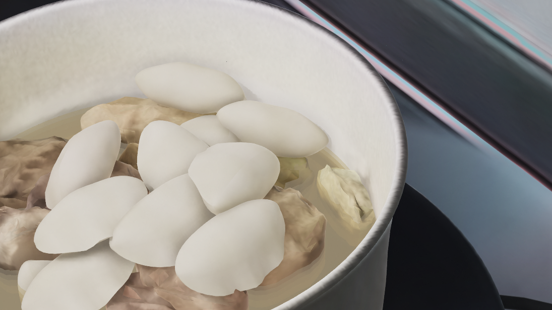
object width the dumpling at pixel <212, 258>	0.028 metres
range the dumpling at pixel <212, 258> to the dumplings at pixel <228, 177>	0.033 metres
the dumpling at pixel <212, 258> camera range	0.481 metres
